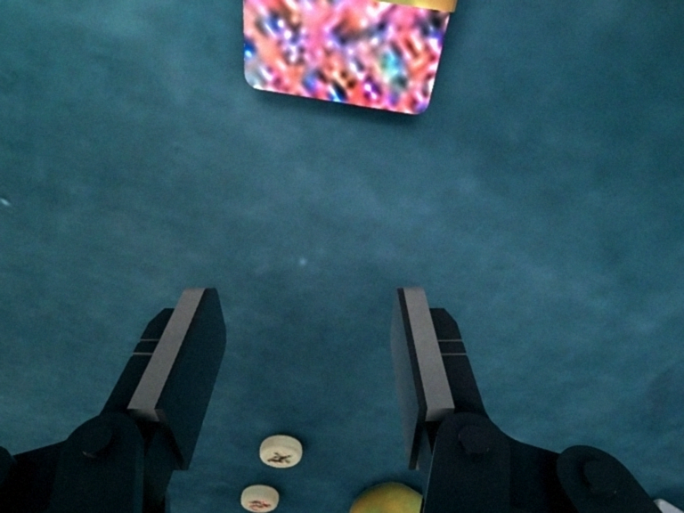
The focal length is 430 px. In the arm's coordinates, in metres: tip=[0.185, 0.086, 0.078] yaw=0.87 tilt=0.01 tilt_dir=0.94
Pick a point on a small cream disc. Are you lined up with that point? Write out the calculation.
Small cream disc: pixel (263, 503)
Going straight down, the gripper lands at: (317, 195)
Error right in the image ~ -0.045 m
Error up in the image ~ -0.240 m
Image right, in the arm's axes = (cos(yaw), sin(yaw)) = (cos(0.87), sin(0.87)) = (0.645, 0.764)
Image up, in the arm's axes = (-sin(yaw), cos(yaw)) = (-0.764, 0.645)
Move = error right * image right + error up * image up = -0.045 * (0.645, 0.764) + (-0.240) * (-0.764, 0.645) = (0.154, -0.189) m
Goal = tip + move = (0.185, 0.086) + (0.154, -0.189) = (0.339, -0.103) m
Length of the move = sqrt(0.154**2 + (-0.189)**2) = 0.244 m
Lined up (within 0.02 m)? 0.244 >= 0.02, so no
